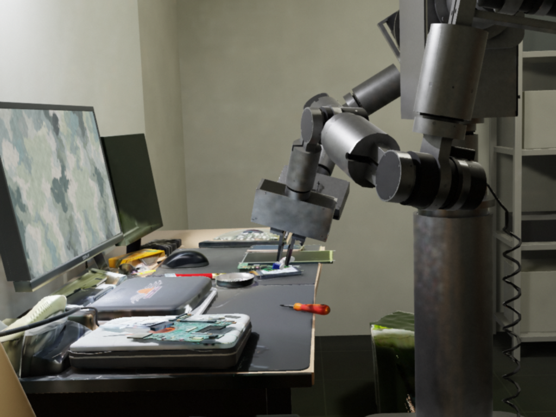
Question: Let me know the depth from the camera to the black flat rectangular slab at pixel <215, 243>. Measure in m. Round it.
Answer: The black flat rectangular slab at pixel <215, 243> sits about 2.1 m away.

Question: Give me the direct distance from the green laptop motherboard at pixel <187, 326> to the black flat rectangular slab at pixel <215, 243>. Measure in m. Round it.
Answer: 1.0 m

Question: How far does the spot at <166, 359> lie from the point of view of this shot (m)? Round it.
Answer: 1.1 m.

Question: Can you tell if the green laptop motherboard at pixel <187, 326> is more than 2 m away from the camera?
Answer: No

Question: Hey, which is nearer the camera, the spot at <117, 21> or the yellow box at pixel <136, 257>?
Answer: I'd say the yellow box at pixel <136, 257>.

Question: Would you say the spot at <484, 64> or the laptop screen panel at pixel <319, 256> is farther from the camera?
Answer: The more distant is the laptop screen panel at pixel <319, 256>.

